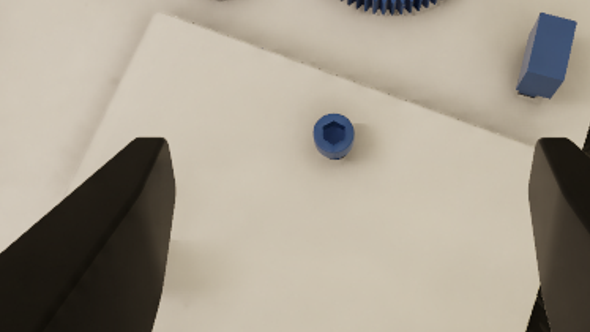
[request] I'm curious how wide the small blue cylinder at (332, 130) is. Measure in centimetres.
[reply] 1.2
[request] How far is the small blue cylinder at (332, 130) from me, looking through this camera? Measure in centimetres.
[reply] 24.9
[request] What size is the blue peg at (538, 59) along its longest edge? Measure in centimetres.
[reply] 2.7
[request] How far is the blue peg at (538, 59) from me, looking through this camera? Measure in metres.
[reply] 0.253
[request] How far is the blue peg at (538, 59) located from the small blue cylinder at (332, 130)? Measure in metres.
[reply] 0.069
